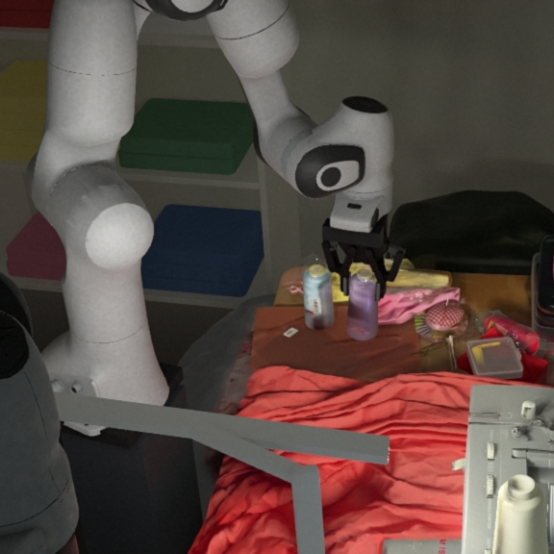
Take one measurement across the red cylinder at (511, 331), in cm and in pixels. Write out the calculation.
Physical size: about 13.0 cm
Opposite edges: (478, 317), (546, 346)
Apparent size = sqrt((546 - 478)^2 + (346 - 317)^2) = 74 px
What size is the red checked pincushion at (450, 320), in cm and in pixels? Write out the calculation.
Physical size: about 7.4 cm
Opposite edges: (426, 320), (468, 320)
Apparent size = 468 - 426 = 42 px
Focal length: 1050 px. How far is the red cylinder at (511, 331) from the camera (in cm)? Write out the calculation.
Distance from the camera = focal length * physical size / apparent size = 1050 * 13.0 / 74 = 184.5 cm
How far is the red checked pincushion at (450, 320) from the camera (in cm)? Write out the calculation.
Distance from the camera = focal length * physical size / apparent size = 1050 * 7.4 / 42 = 185.0 cm
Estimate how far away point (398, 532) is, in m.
1.359
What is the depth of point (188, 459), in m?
1.694
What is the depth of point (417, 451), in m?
1.477
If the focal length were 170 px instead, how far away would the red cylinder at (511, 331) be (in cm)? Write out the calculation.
Distance from the camera = focal length * physical size / apparent size = 170 * 13.0 / 74 = 29.9 cm
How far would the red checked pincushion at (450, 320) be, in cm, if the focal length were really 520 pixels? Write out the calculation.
Distance from the camera = focal length * physical size / apparent size = 520 * 7.4 / 42 = 91.6 cm
